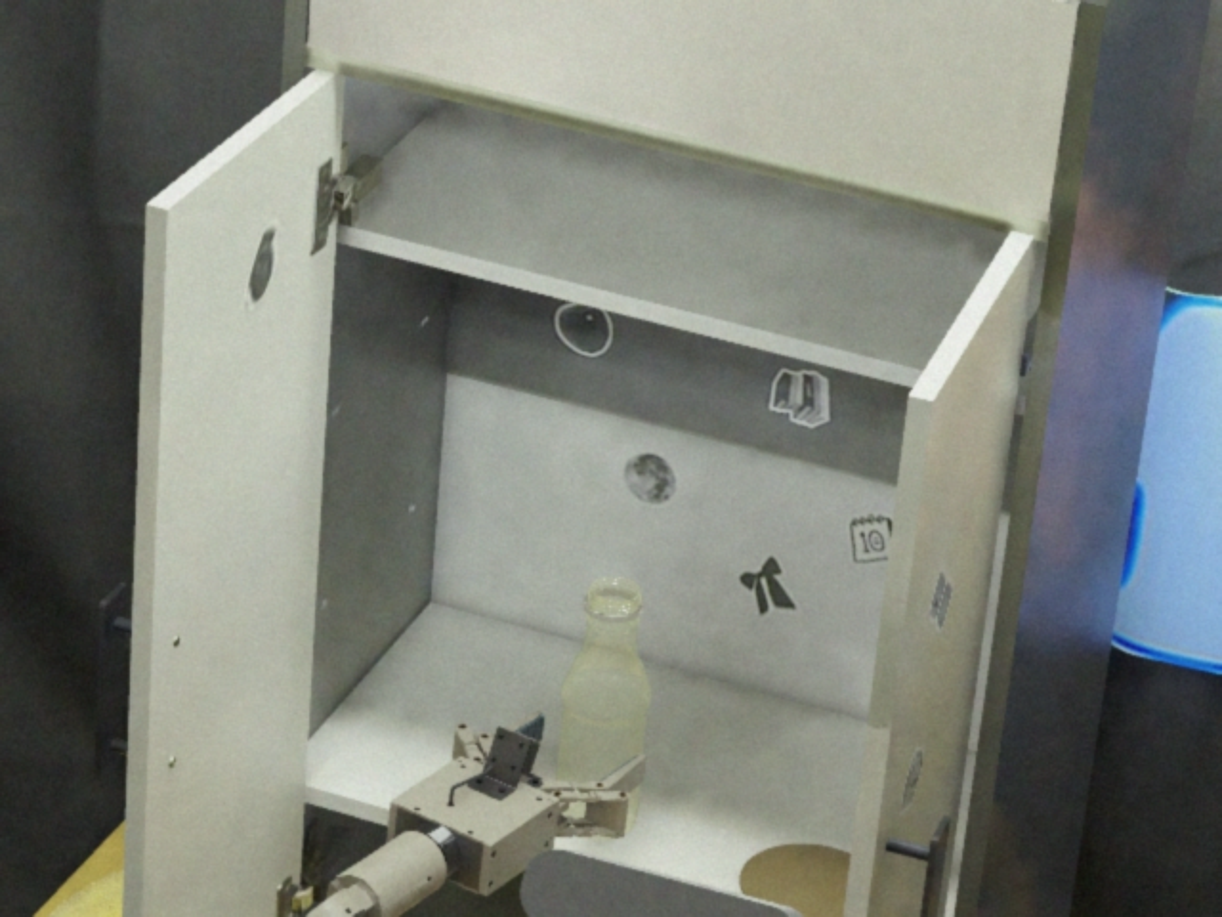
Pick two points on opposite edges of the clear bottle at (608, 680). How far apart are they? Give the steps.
Actual span ≈ 5.7 cm
Endpoints: (565, 678), (648, 683)
Span in the image = sqrt((648 - 565)^2 + (683 - 678)^2) = 83 px
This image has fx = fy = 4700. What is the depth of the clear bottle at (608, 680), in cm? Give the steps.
Depth = focal length * actual span / span in the image = 4700 * 5.7 / 83 = 322.8 cm
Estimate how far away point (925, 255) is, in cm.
309.9
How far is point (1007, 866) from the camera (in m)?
3.14
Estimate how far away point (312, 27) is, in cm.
297.1
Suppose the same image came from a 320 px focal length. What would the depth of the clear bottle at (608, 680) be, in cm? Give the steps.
Depth = focal length * actual span / span in the image = 320 * 5.7 / 83 = 22.0 cm
